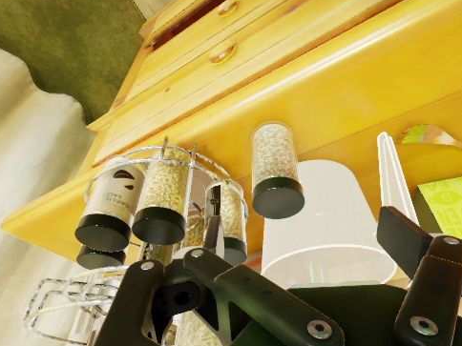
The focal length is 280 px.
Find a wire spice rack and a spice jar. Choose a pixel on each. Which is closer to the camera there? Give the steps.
Wire spice rack: at (88, 302), depth ≈ 17.2 cm
Spice jar: at (164, 177), depth ≈ 24.8 cm
Compare the depths: 17.2 < 24.8
Answer: wire spice rack
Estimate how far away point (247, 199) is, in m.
0.37
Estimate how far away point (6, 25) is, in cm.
98.3
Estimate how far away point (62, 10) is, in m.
0.95
